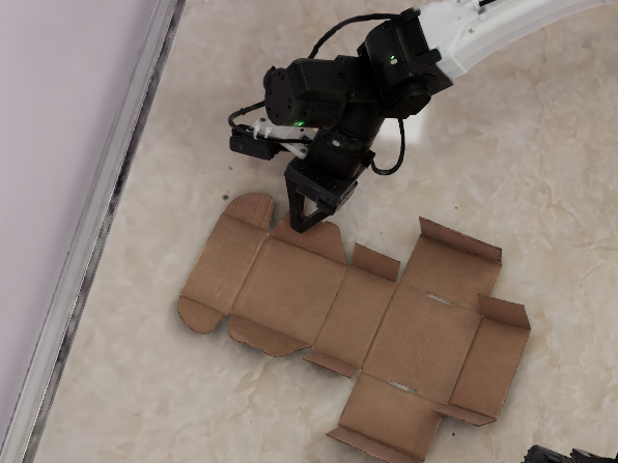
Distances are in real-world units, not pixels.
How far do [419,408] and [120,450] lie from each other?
12.54 inches

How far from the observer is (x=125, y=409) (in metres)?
1.121

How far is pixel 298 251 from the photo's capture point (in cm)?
116.2

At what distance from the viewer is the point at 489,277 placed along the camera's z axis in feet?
3.700

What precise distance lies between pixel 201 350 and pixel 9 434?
225mm

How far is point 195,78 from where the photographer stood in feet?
4.123

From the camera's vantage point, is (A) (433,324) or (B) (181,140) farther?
(B) (181,140)

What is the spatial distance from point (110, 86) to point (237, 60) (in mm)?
155

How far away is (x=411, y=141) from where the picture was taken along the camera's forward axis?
1.200 metres

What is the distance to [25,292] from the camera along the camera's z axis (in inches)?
44.29

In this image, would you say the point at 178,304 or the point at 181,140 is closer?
the point at 178,304

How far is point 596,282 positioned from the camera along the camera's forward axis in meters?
1.119

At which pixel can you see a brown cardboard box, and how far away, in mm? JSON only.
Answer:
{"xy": [243, 264], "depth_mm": 1163}

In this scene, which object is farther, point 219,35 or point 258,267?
point 219,35

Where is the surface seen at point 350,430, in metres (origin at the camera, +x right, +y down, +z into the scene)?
(0.045, 0.210, 1.085)

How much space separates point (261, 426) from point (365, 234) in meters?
0.242

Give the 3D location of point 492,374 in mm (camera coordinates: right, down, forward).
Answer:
(194, 152, 1076)

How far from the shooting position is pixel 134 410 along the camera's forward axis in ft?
3.673
